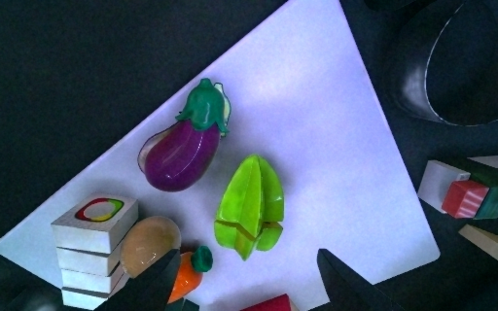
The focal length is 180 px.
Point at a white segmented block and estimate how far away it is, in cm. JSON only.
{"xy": [86, 232], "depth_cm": 11.9}
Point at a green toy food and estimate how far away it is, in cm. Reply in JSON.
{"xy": [251, 183], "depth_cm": 11.6}
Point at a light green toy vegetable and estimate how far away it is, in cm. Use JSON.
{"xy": [233, 237], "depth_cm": 12.6}
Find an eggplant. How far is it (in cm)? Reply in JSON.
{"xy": [190, 148], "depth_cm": 10.3}
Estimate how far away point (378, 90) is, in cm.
12.9
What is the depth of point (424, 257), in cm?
18.4
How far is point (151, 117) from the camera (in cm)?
12.7
